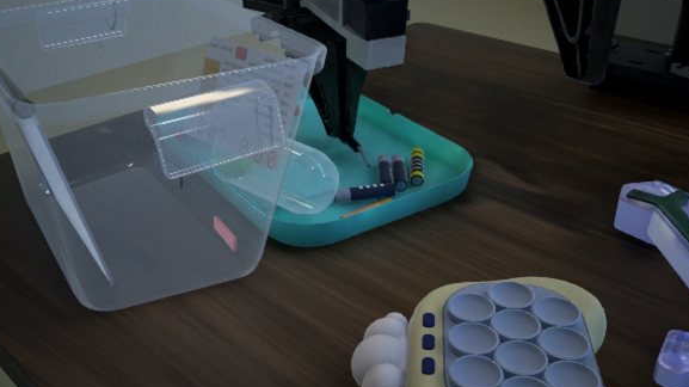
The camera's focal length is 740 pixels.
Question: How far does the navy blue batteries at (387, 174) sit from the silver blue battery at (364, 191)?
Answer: It's about 1.1 in.

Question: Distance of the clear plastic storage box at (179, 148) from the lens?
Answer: 13.3 in.

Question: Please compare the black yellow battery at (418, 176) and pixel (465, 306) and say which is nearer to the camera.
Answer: Pixel (465, 306), I think.

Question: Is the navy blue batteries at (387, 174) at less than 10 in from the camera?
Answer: No.

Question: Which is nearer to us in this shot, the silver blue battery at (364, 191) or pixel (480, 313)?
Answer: Pixel (480, 313) sits closer.

